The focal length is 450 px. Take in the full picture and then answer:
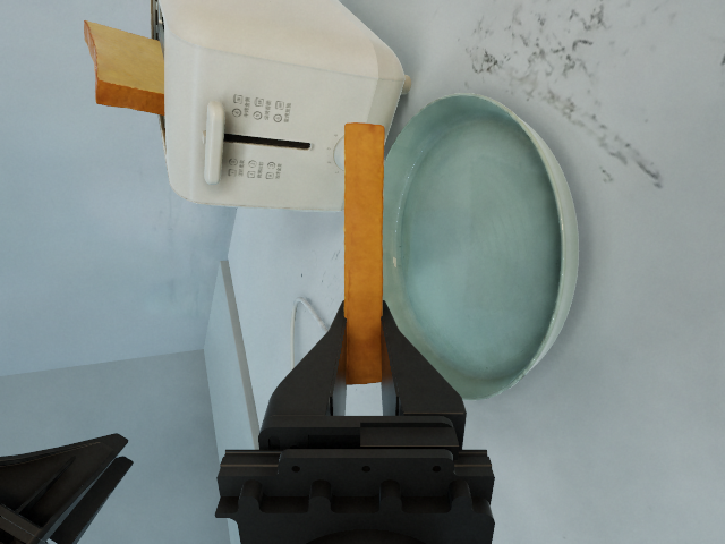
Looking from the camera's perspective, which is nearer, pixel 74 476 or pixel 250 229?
pixel 74 476

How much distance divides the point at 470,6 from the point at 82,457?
42.0 centimetres

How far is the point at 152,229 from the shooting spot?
91.7cm

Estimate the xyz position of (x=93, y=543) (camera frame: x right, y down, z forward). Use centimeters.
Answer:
(-67.6, 68.2, 112.3)

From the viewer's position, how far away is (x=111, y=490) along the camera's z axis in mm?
405

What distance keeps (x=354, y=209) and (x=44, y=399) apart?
1.437 m

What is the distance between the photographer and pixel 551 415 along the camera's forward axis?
0.773ft

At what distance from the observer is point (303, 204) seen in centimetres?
33.9

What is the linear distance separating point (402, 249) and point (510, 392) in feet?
0.449

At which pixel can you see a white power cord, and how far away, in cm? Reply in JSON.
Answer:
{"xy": [291, 346], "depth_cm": 60.2}

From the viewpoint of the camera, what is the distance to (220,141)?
266 millimetres

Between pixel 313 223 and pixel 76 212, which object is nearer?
pixel 313 223

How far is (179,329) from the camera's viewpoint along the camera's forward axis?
1319mm

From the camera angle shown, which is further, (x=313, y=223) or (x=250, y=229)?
(x=250, y=229)

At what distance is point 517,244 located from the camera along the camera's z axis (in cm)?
24.3

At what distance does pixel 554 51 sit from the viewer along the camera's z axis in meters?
0.220

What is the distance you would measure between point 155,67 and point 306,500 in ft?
1.115

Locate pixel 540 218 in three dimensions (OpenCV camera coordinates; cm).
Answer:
(9.1, -2.7, 22.8)
